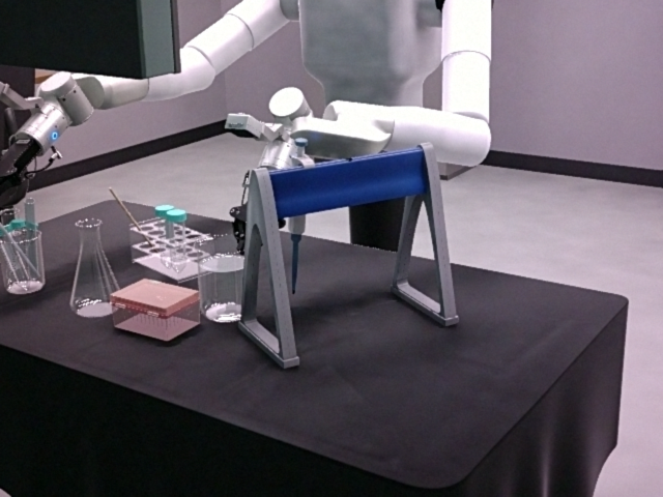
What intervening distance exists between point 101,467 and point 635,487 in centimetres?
149.9

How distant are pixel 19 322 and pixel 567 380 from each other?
2.761 feet

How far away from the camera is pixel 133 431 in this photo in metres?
1.311

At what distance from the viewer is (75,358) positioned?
1381mm

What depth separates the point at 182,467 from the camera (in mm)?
1266

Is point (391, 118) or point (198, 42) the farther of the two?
point (198, 42)

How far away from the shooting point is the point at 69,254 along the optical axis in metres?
1.815

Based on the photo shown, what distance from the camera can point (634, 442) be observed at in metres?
2.562

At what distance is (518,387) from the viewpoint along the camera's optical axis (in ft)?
4.171

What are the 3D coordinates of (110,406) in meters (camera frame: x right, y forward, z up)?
(-0.305, 1.322, -0.218)

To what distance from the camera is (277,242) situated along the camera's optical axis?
131.7 centimetres

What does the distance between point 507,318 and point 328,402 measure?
38.1 centimetres

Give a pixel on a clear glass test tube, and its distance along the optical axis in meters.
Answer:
(29,210), 1.567 meters

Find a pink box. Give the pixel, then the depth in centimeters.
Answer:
(149, 298), 145.0 centimeters

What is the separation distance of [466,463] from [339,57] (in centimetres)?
103.8

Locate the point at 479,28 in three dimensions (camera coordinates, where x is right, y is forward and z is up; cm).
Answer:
(26.8, 174.1, 40.0)

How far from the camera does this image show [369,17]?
72.69 inches

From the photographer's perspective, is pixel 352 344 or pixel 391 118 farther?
pixel 391 118

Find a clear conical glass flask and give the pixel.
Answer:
(97,282)

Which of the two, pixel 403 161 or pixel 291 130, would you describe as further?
pixel 291 130
